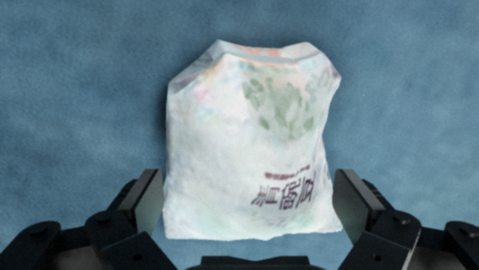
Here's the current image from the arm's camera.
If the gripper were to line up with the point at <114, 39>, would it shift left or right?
Left
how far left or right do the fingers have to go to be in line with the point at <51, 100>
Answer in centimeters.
11.8 centimetres left
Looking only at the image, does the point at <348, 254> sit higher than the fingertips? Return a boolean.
False
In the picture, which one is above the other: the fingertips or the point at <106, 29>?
The point at <106, 29>
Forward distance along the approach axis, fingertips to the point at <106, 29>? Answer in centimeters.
3.6 centimetres
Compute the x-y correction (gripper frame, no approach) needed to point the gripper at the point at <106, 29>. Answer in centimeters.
7.8 centimetres left and 7.4 centimetres up
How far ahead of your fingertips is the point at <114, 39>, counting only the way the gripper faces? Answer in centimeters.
3.6 centimetres
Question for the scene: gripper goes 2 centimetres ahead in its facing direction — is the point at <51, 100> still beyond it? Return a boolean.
True
